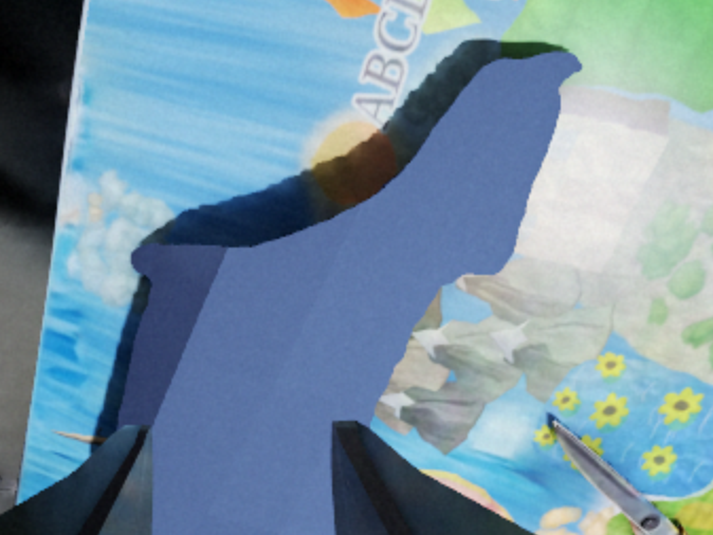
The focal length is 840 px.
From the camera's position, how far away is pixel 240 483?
15.03 inches

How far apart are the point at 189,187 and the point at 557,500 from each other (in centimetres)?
24.6

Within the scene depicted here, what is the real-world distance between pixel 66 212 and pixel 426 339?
169 millimetres

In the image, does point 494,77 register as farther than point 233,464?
No

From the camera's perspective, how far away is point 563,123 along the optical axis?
346 mm

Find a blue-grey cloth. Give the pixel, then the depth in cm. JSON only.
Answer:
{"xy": [328, 299], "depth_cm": 34.1}

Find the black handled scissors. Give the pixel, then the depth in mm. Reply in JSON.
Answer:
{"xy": [659, 531], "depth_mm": 441}

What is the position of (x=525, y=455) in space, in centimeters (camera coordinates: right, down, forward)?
(8.1, 9.2, 42.2)

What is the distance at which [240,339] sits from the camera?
0.34 m

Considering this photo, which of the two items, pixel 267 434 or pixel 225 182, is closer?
pixel 225 182

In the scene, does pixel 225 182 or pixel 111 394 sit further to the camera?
pixel 111 394

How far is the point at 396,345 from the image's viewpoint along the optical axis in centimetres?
36.5

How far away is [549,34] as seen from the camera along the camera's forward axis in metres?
0.33

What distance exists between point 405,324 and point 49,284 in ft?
0.51

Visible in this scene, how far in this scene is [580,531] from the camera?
1.470 ft

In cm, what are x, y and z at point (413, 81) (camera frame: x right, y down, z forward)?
(2.1, -7.2, 33.1)

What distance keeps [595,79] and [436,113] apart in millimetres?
61

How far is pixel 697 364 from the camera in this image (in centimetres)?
40.6

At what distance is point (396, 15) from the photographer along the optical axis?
31.9cm
